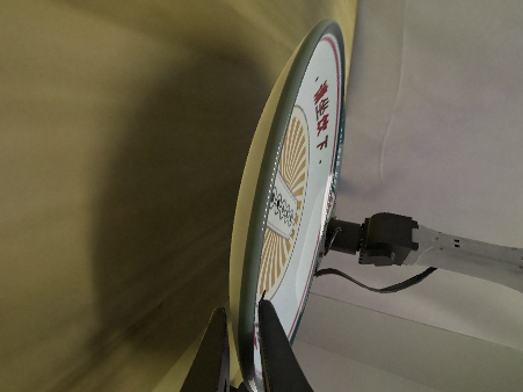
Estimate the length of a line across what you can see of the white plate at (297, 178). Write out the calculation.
Physical size ~ 12.2 cm
Edge pixels: (246, 387), (319, 20)
Size in the image = sqrt((319 - 246)**2 + (387 - 20)**2) = 374 px
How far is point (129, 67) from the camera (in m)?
0.084
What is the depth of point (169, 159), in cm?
10.8
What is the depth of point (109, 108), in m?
0.080
